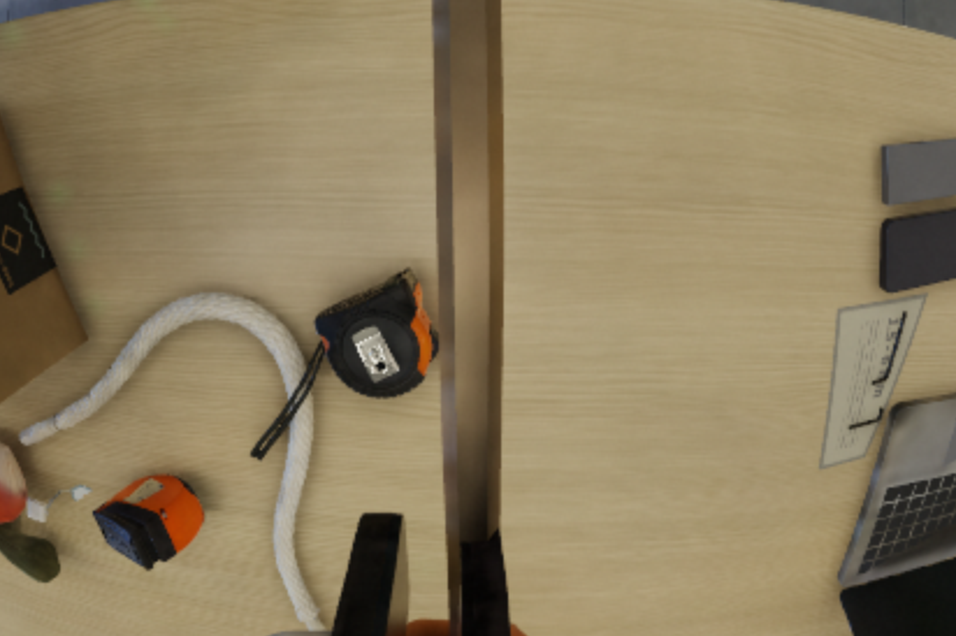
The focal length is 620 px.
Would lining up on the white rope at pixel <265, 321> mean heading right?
No
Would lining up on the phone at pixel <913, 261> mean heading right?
Yes
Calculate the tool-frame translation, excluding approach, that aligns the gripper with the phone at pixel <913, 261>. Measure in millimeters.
right by 344, down by 26
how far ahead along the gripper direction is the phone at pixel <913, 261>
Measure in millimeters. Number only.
282
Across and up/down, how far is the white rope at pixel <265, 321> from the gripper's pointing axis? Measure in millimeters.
left by 127, down by 72
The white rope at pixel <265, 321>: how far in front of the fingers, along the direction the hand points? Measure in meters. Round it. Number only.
0.29
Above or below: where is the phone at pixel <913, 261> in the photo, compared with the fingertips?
Above
